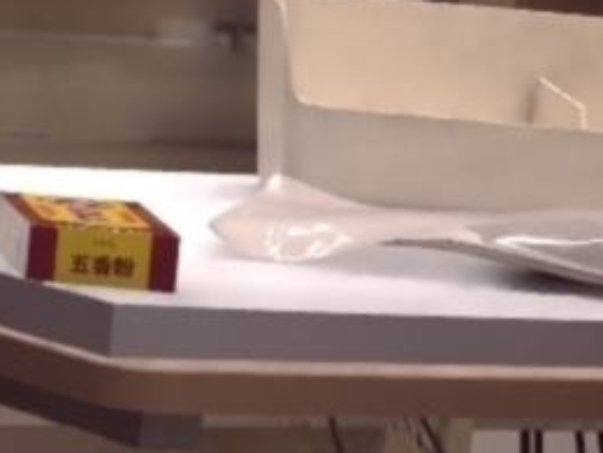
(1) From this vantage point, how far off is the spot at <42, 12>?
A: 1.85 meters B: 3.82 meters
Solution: B
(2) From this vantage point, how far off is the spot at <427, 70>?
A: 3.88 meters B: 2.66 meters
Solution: B
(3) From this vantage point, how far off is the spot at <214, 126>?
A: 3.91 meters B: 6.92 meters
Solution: A
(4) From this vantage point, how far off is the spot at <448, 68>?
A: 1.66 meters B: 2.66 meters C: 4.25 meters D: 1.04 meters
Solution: B
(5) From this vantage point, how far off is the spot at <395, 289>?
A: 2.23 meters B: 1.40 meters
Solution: A
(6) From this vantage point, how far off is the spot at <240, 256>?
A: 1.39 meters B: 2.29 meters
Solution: B
